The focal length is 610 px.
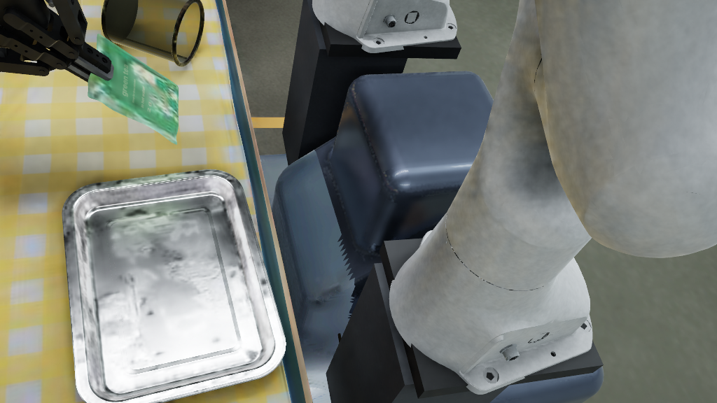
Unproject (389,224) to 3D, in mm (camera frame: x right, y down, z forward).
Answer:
(40, 30, 785)

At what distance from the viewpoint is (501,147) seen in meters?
0.455

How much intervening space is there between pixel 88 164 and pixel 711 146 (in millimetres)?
611

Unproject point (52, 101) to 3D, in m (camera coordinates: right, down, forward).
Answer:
(-0.362, -0.118, 0.723)

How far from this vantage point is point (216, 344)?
0.586 meters

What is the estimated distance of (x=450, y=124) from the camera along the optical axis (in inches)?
31.41

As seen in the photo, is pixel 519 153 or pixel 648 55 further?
pixel 519 153

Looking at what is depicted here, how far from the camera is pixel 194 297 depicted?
2.002 ft

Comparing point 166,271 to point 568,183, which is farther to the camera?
point 166,271

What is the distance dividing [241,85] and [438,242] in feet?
1.298

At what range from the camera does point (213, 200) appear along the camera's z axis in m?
0.684

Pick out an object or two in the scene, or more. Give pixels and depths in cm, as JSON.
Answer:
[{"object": "green flat packet", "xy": [124, 96], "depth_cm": 60.6}, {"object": "metal tray", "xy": [190, 332], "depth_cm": 58.7}]

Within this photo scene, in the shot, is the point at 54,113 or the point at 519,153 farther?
the point at 54,113

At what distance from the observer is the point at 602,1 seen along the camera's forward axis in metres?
0.286

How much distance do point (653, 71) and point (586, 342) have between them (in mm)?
429

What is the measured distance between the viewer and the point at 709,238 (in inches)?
12.36

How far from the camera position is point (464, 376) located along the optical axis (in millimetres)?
595

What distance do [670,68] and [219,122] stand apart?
1.869 ft
